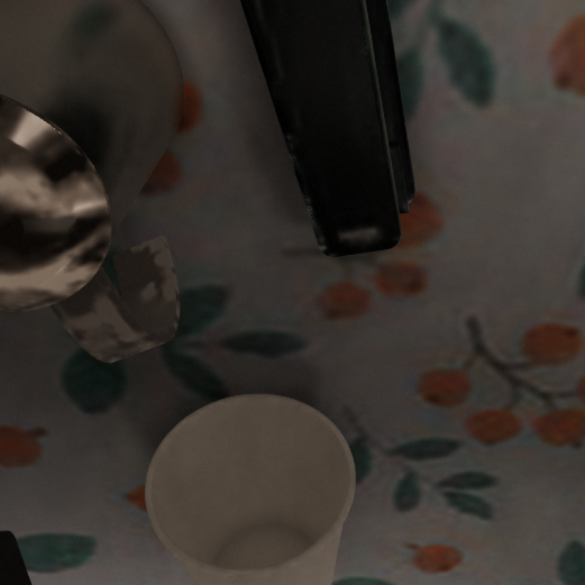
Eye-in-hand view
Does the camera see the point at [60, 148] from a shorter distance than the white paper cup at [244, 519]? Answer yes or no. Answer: Yes
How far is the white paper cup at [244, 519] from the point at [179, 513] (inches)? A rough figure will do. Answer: 2 inches
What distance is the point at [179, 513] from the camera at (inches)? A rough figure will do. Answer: 15 inches
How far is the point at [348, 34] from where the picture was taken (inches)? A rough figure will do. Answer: 9 inches
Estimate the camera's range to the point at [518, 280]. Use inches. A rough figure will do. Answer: 13 inches
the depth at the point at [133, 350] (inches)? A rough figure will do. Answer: 11 inches
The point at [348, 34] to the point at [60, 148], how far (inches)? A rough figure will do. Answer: 3 inches
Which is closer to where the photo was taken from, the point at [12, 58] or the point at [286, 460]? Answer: The point at [12, 58]
